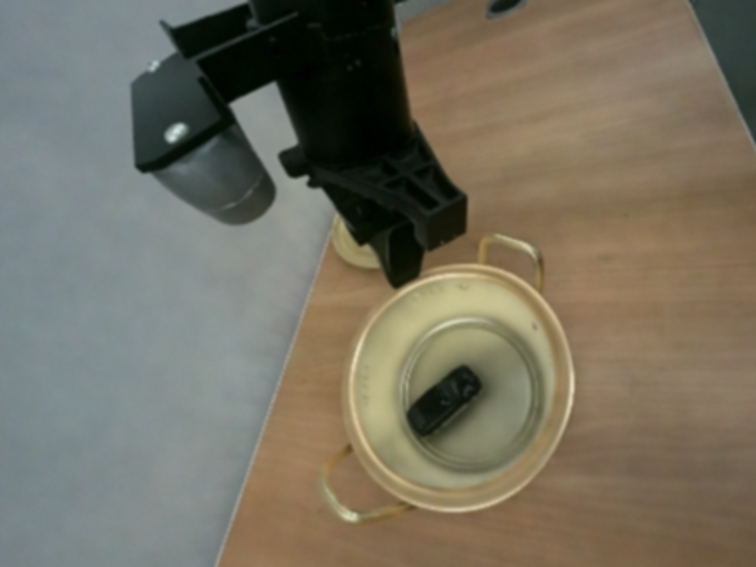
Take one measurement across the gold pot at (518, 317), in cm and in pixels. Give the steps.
True size ≈ 16.3 cm
Opposite edges: (343, 417), (570, 344)
Size in the image = √((570 − 343)² + (417 − 344)²) = 238 px
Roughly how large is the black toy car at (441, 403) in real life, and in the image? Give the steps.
True size ≈ 6.7 cm
Opposite edges: (413, 428), (475, 373)
Size in the image = √((475 − 413)² + (428 − 373)²) = 83 px
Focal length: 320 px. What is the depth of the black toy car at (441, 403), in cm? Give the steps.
Distance from the camera = focal length × true size ÷ size in the image = 320 × 6.7 ÷ 83 = 25.8 cm
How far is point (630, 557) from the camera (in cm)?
19.4
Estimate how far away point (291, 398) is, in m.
0.34
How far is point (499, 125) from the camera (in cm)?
42.3
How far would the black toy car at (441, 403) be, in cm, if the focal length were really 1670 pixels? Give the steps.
Distance from the camera = focal length × true size ÷ size in the image = 1670 × 6.7 ÷ 83 = 134.8 cm
